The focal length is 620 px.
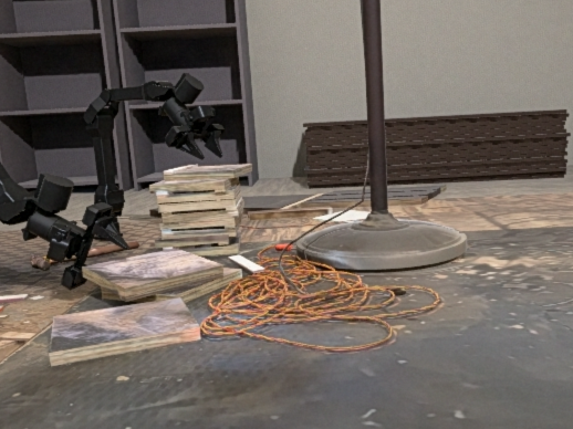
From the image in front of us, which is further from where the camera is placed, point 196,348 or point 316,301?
point 316,301

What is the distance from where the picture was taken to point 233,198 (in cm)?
156.1

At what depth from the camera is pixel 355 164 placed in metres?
3.056

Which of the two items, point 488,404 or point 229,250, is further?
point 229,250

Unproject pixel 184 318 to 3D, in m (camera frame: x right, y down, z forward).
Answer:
(-0.166, 0.171, 1.018)

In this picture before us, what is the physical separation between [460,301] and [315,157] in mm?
2044

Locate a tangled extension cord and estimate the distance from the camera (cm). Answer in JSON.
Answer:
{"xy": [397, 289], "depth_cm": 113.1}

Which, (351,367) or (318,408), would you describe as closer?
(318,408)

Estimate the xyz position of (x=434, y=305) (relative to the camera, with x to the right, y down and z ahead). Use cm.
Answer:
(25.4, 15.7, 104.2)

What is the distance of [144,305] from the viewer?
111.3 centimetres

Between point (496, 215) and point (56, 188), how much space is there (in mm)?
1405

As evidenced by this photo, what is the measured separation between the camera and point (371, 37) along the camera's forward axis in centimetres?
139.8

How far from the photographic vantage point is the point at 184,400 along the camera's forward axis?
29.97 inches

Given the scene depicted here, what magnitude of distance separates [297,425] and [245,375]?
16.3 centimetres

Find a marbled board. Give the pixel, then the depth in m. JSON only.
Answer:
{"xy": [86, 326], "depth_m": 1.018}

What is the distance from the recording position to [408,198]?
94.14 inches

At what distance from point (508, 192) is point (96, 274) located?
6.213 ft

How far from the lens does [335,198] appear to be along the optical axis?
2.478 metres

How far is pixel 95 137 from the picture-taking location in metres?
1.914
